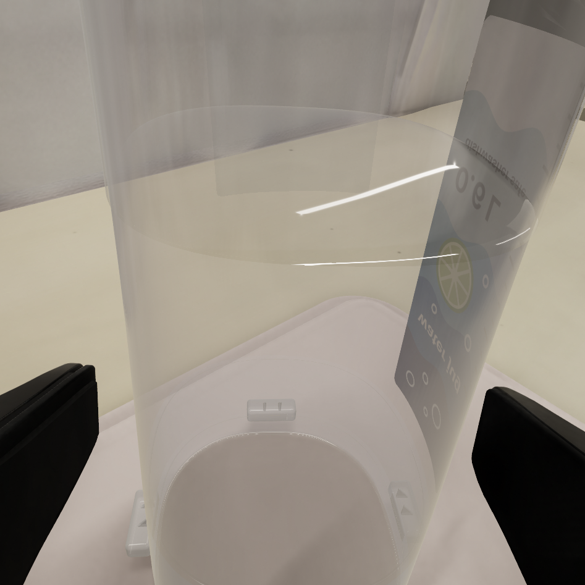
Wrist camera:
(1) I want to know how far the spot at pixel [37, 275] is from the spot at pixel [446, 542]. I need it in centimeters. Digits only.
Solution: 25.7
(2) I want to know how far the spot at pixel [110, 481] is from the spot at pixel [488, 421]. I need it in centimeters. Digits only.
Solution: 12.6
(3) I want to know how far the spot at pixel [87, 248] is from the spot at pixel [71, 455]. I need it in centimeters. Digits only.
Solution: 23.3
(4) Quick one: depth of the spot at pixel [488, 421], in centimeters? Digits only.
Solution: 11.8
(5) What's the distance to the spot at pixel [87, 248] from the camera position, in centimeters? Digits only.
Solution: 31.2
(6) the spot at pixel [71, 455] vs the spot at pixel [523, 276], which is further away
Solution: spot at pixel [523, 276]
